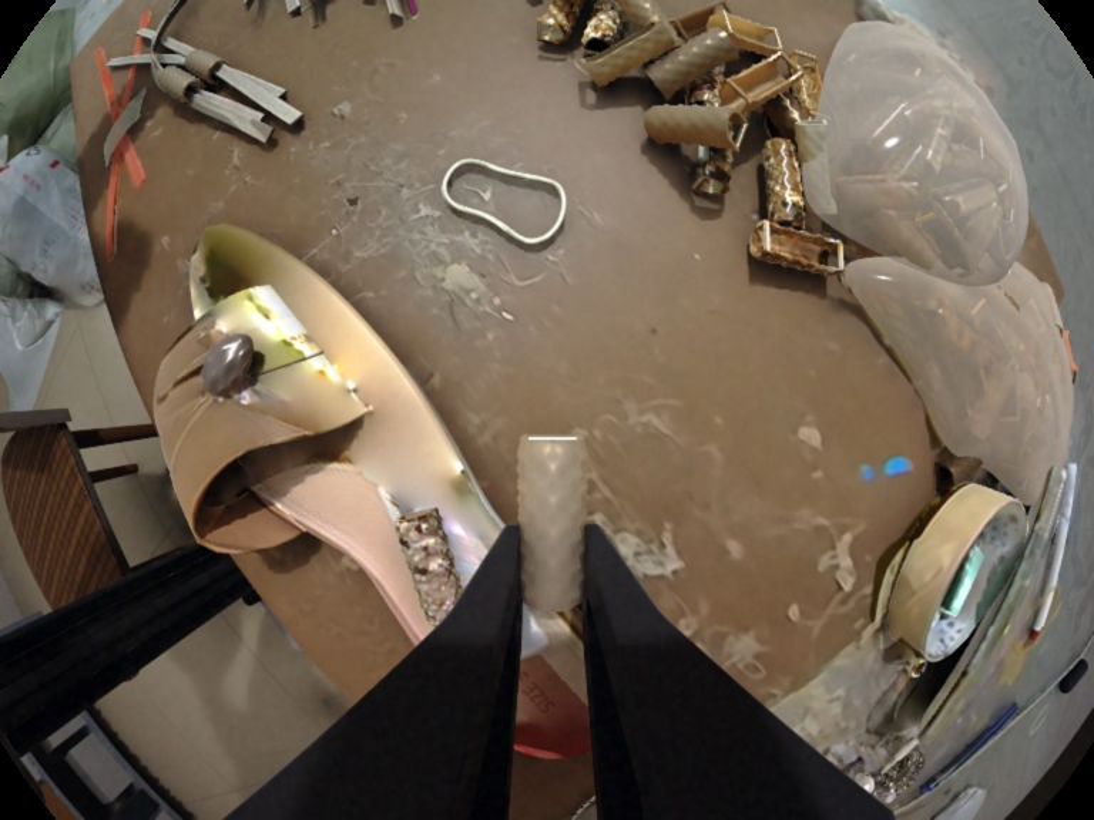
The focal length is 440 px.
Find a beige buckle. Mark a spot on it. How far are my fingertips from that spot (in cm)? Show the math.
Where the fingertips would meet: pixel (552, 543), depth ~ 9.1 cm
Beige buckle: pixel (560, 574), depth ~ 8.1 cm
Forward = object depth - fingertip depth = 8.1 - 9.1 = -1.0 cm
Right of the fingertips ~ 0.2 cm
Down from the fingertips ~ 0.3 cm
Straight-line distance = sqrt(forward**2 + right**2 + down**2) = sqrt((-1.0)**2 + 0.2**2 + 0.3**2) = 1.1 cm
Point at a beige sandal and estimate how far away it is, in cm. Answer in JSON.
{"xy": [225, 383], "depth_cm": 10.1}
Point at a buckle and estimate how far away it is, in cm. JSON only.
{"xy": [764, 77], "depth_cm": 11.9}
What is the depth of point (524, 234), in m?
0.14
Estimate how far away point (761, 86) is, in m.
0.12
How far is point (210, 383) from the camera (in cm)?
9.8
